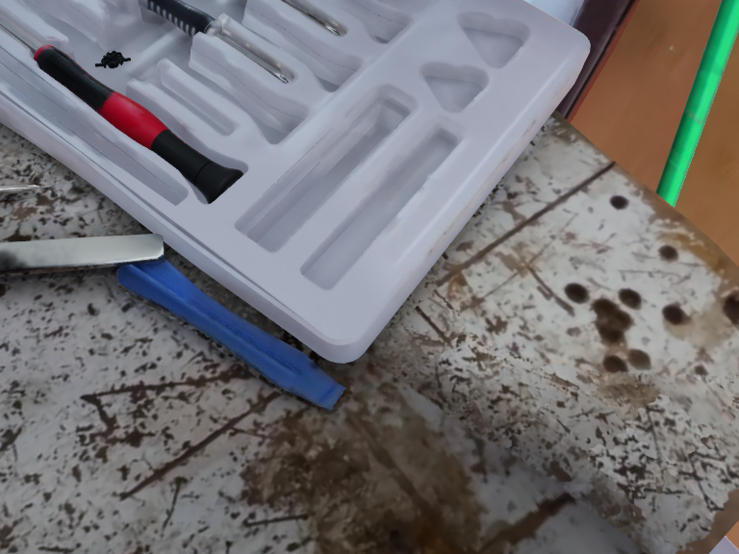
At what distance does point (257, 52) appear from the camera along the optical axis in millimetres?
270

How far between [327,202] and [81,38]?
129mm

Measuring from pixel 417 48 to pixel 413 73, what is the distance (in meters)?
0.015

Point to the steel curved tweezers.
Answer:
[52, 256]

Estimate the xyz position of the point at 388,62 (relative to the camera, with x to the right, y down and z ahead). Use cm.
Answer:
(0.7, -8.3, 27.6)

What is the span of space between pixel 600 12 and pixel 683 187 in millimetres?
197

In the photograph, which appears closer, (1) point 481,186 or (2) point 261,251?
(2) point 261,251

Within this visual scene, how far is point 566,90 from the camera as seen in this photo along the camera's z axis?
0.992ft

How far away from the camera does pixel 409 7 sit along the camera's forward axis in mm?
296

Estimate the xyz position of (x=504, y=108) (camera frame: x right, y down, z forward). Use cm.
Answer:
(5.1, -6.4, 27.4)

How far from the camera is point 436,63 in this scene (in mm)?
281

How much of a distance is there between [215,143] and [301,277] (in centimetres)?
6.0

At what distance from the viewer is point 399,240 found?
23.3 cm

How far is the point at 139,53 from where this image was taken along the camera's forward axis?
278 millimetres

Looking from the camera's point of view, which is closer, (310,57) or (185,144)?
(185,144)

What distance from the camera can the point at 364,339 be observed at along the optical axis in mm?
218

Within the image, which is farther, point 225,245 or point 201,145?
point 201,145

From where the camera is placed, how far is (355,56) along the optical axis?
10.84 inches
